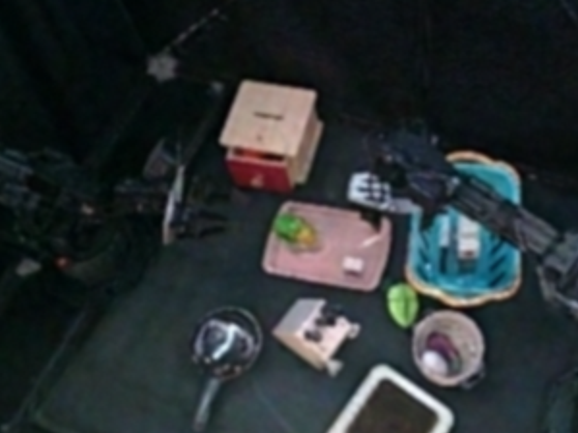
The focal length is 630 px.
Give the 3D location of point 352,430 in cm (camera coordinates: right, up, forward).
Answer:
(10.4, -33.4, 100.1)

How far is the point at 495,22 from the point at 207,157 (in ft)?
2.140

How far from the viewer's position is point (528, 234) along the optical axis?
0.696 m

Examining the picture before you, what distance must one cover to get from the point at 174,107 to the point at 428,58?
58.9 cm

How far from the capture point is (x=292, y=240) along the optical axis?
1175 millimetres

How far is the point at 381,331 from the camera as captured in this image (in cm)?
110.1

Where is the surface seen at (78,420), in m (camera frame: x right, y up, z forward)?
(-0.331, -0.329, 1.125)

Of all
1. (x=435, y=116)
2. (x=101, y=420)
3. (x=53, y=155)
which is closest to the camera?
(x=53, y=155)

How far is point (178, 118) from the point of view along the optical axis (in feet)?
4.572

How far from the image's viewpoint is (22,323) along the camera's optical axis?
1.226 metres

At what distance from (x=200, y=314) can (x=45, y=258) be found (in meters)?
0.303

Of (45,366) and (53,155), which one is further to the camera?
(45,366)

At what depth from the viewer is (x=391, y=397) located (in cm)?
101.3

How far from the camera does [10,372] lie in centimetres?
118.6

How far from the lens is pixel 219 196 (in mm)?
1094

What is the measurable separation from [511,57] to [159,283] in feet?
2.426

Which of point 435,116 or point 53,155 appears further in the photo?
point 435,116
